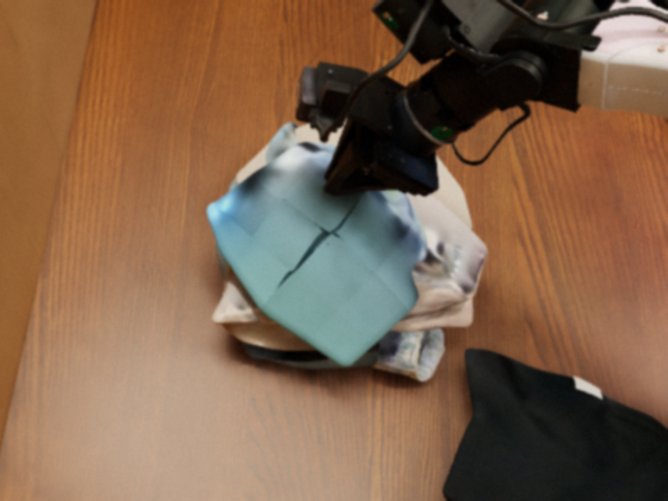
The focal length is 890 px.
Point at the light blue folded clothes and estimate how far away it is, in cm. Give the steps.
Pixel: (312, 238)
Opposite edges: (268, 163), (389, 329)
Span in the image = √((389 − 268)² + (329 − 163)²) = 205 px
Physical span ≈ 19.7 cm
Distance = focal length × physical span / span in the image = 890 × 19.7 / 205 = 85.5 cm
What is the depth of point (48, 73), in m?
1.025
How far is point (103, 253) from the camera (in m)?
1.021
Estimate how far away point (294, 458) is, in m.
0.887
